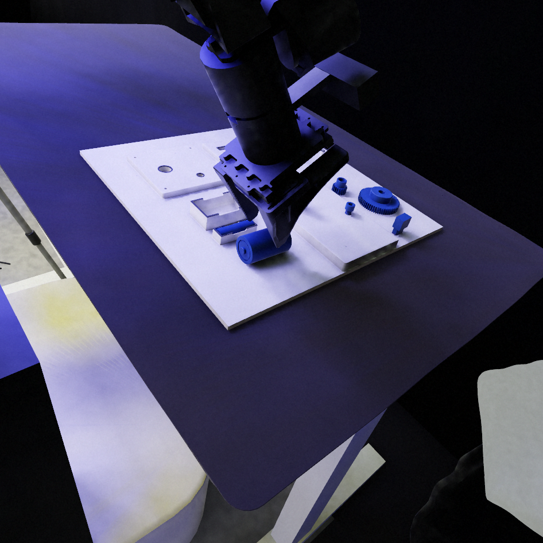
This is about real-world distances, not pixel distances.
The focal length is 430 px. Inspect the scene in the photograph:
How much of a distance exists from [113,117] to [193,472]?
2.109 feet

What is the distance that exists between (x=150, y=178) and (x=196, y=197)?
67mm

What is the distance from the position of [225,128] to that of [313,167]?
0.415 metres

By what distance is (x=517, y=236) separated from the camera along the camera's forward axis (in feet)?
2.155

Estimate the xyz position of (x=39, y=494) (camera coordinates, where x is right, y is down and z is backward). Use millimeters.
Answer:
(-259, 249, -485)

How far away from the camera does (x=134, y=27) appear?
3.799 feet

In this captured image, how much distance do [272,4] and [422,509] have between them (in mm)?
1007

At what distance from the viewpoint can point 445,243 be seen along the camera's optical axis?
1.993 feet

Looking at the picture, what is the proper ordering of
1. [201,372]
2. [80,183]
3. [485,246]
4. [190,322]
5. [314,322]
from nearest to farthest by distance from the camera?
[201,372] → [190,322] → [314,322] → [80,183] → [485,246]

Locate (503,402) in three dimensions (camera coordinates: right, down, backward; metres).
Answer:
(0.361, 0.203, -0.664)

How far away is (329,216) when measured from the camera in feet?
1.880

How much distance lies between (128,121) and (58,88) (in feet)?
0.569

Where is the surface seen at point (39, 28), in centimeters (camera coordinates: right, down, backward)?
(-55.0, -57.5, -101.4)

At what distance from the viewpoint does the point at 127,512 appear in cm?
72.0

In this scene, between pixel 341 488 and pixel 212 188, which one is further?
pixel 341 488

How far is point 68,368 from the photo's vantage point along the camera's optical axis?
2.952ft

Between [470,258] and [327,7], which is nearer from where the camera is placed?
[327,7]

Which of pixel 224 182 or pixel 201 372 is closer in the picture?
pixel 201 372

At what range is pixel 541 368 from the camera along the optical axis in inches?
28.73

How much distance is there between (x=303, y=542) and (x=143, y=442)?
1.568 feet

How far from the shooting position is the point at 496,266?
0.586m

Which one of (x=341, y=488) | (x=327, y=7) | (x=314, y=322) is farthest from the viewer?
(x=341, y=488)

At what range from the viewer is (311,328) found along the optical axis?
44.2cm
